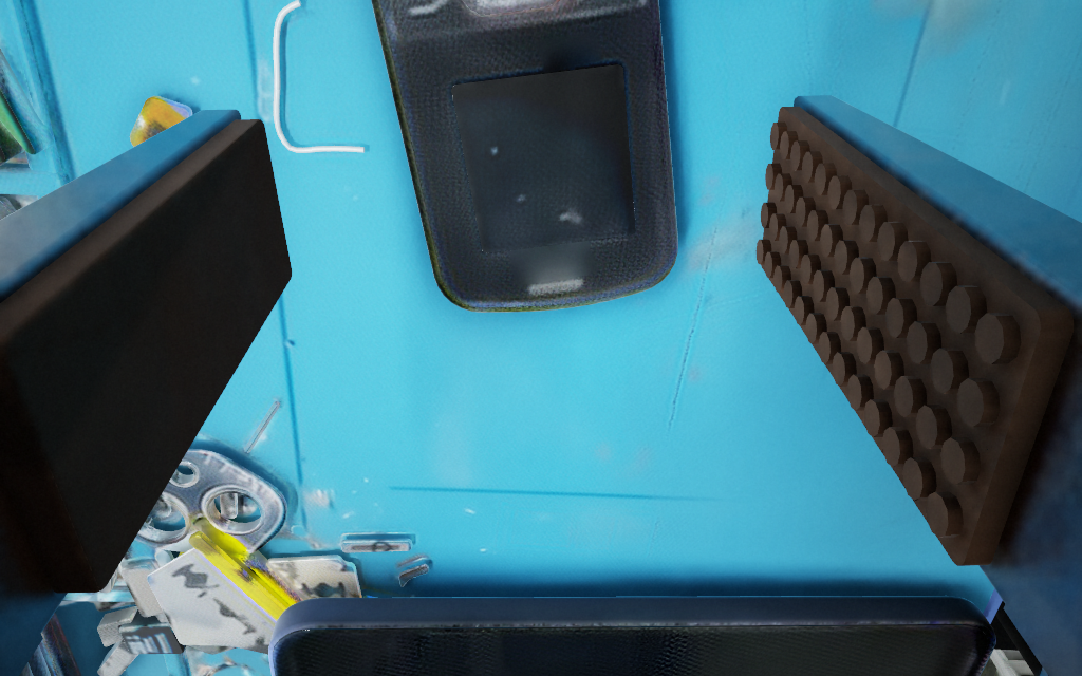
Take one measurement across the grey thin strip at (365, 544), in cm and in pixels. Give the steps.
Real size ≈ 1.7 cm
Endpoints: (341, 546), (411, 543)
Size in pixels = √((411 − 341)² + (546 − 543)²) = 70 px
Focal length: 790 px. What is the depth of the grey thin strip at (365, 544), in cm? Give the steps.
Depth = focal length × real size ÷ size in pixels = 790 × 1.7 ÷ 70 = 19.2 cm
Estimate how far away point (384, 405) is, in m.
0.172
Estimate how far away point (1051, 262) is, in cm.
5.0
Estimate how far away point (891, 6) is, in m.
0.134
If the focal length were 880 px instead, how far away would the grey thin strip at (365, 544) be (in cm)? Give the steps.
Depth = focal length × real size ÷ size in pixels = 880 × 1.7 ÷ 70 = 21.4 cm
